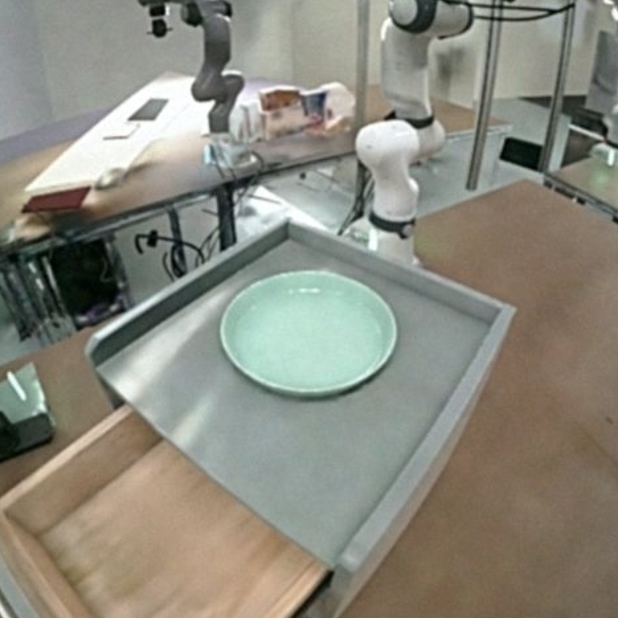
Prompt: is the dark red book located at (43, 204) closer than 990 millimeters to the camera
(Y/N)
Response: N

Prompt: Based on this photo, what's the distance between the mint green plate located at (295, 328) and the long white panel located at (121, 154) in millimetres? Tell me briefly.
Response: 1808 millimeters

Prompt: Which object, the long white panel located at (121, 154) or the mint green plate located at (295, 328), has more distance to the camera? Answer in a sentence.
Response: It's the long white panel.

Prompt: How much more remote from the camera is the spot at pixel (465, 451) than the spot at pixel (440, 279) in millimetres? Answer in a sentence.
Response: It's 213 millimeters deeper.

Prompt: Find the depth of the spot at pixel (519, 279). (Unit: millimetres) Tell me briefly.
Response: 1116 millimeters or so.

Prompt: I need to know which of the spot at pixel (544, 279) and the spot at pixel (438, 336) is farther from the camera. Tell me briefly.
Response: Probably the spot at pixel (544, 279).

